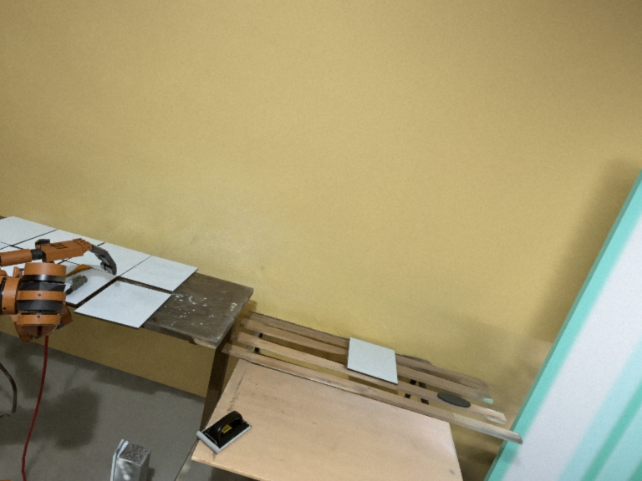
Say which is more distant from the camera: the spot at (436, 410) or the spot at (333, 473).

The spot at (436, 410), by depth.

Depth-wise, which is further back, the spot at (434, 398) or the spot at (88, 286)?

The spot at (434, 398) is the more distant one.

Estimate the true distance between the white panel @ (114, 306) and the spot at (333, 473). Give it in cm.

Estimated: 106 cm.

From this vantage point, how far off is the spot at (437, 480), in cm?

Close to 154 cm.

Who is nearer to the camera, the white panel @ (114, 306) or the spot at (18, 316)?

the spot at (18, 316)

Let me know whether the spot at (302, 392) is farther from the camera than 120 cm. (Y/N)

Y

